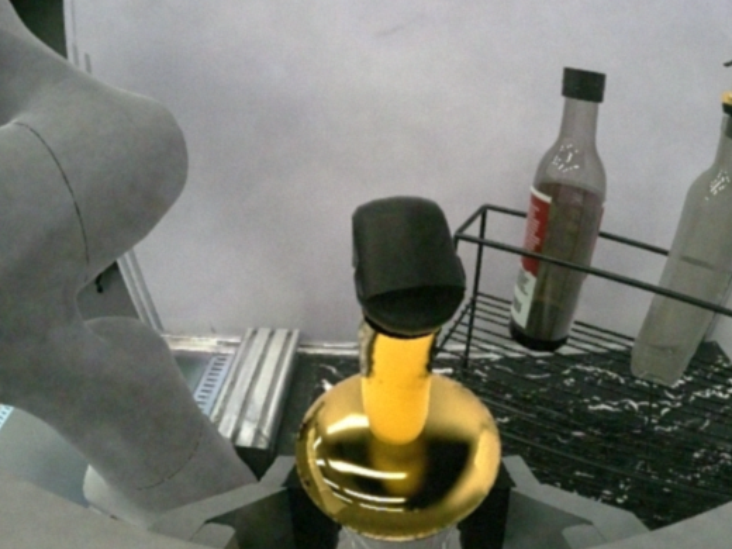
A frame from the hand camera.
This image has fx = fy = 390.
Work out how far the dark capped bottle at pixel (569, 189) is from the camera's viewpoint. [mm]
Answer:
Roughly 250 millimetres.
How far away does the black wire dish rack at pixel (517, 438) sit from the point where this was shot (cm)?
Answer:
Estimated at 22.8 centimetres.
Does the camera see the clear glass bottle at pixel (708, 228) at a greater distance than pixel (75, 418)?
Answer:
Yes.
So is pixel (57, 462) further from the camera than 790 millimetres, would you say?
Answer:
No.
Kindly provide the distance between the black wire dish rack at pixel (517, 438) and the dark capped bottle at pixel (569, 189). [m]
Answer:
Estimated: 0.182 metres.
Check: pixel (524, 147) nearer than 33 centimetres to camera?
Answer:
No.
